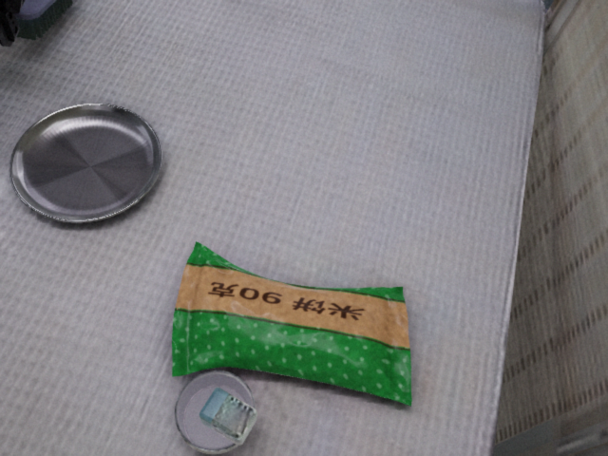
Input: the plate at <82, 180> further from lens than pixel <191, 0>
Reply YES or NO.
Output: NO
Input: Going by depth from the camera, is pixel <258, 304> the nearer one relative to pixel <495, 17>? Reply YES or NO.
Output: YES
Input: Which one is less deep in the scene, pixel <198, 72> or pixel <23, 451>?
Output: Pixel <23, 451>
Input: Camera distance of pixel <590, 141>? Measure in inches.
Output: 23.7 inches
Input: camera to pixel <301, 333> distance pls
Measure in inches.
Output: 18.2 inches
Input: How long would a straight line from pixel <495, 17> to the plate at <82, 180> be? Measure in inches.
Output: 20.3 inches
